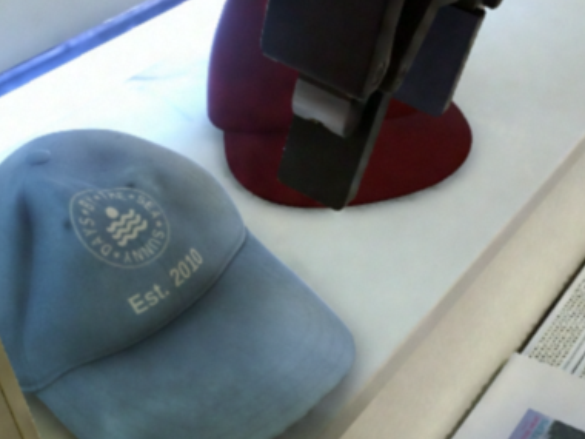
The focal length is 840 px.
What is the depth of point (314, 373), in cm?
41.6
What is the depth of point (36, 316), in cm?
42.7
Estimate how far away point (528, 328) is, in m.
0.718
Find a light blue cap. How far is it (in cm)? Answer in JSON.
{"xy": [113, 310], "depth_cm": 42.4}
